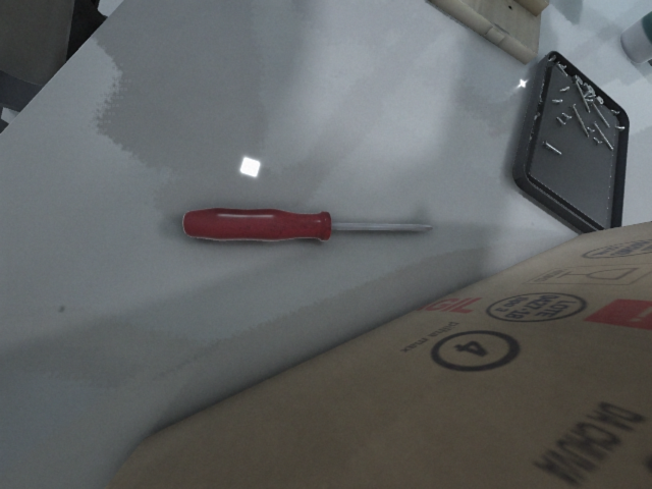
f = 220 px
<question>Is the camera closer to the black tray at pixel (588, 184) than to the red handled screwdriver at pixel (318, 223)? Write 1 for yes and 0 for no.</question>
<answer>0</answer>
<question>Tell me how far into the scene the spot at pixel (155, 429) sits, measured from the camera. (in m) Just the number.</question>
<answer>0.133</answer>
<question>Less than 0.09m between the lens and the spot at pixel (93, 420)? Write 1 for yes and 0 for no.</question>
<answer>0</answer>
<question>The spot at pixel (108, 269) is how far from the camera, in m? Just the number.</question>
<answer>0.139</answer>
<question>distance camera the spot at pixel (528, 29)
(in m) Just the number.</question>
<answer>0.282</answer>
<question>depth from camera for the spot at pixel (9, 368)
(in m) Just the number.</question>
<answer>0.121</answer>
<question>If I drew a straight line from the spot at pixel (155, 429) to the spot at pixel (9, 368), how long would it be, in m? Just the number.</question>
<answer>0.084</answer>
